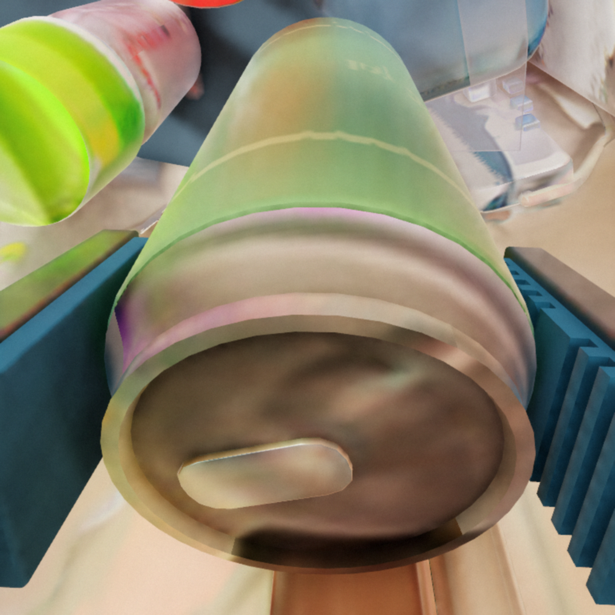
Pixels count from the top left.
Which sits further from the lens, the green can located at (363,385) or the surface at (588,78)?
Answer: surface at (588,78)
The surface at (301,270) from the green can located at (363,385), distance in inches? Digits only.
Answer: 0.5
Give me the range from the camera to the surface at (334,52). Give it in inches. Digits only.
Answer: 3.9
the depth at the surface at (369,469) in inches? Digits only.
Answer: 2.2
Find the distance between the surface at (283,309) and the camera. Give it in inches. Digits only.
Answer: 1.6
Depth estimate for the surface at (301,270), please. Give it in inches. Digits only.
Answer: 1.7
